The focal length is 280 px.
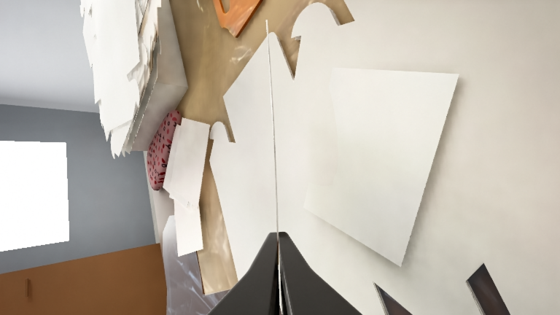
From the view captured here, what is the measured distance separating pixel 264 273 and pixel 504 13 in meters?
0.170

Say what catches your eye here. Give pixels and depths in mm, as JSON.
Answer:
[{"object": "orange cutting board", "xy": [230, 19], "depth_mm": 342}, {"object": "white card", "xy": [392, 185], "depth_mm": 180}, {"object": "white cutout", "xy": [106, 20], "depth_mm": 465}]

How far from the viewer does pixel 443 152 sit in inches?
6.32

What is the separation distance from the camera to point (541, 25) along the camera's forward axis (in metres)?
0.129

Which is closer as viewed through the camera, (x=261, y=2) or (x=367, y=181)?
(x=367, y=181)

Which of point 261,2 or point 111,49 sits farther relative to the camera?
point 111,49

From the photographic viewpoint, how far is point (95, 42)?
55.8cm

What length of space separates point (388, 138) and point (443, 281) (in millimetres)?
91

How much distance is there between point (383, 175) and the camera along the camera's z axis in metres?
0.185

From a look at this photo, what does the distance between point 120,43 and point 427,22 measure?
0.434 m

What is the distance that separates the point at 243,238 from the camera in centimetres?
31.9

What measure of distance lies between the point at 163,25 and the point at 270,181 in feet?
1.222

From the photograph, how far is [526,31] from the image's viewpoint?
5.24 inches

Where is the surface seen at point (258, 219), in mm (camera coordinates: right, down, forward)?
(-23, 66, 295)

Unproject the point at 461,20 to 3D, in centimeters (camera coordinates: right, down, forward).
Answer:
(10.1, -7.6, 15.4)

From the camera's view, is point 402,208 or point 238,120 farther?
point 238,120

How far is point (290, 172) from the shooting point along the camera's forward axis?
256mm

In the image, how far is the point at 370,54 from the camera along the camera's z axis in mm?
195
